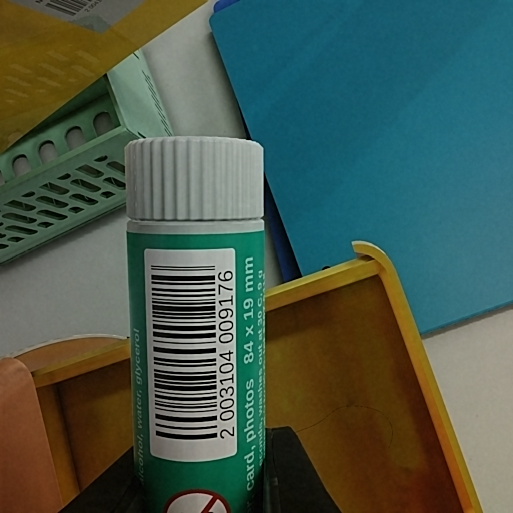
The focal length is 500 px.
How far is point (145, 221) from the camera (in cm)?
6.5
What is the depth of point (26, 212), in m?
0.301
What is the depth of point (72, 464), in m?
0.233
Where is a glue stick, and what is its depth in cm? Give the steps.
Location: (199, 223)
Endpoints: (129, 326), (264, 323)
Apparent size = sqrt((264 - 129)^2 + (326 - 323)^2) = 135 px
Physical size ≈ 1.8 cm
Depth = focal length * physical size / apparent size = 500 * 1.8 / 135 = 6.7 cm
